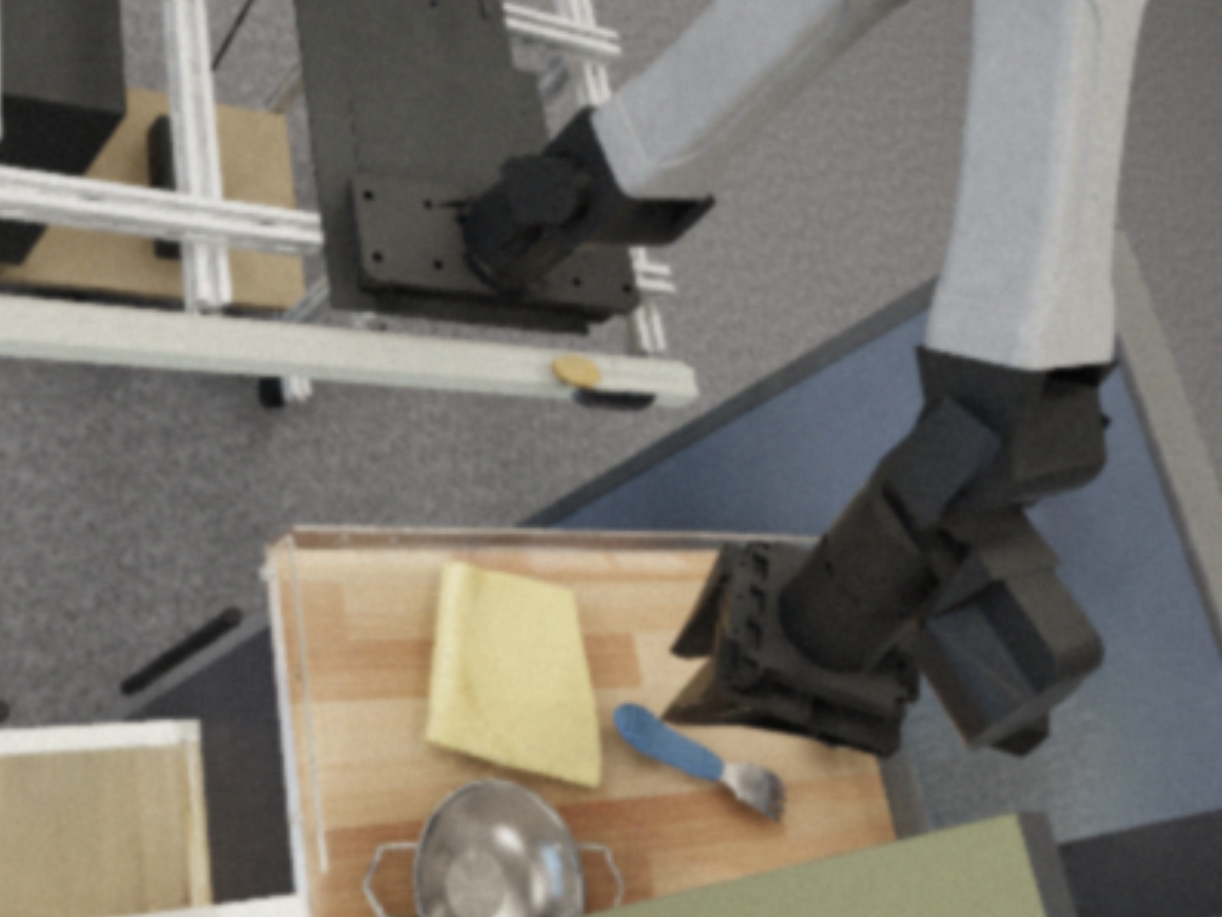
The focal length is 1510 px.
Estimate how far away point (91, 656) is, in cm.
130.4
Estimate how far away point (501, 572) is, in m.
0.834
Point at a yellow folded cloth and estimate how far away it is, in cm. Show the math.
Location: (510, 705)
Edges: (511, 764), (530, 580)
Apparent size = √((530 − 511)² + (764 − 580)²) = 185 px
Real size ≈ 10.2 cm
Distance from the camera = focal length × real size / apparent size = 1510 × 10.2 / 185 = 83.3 cm
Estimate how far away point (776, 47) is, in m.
0.710
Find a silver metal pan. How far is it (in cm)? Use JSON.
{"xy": [473, 835], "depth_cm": 76.1}
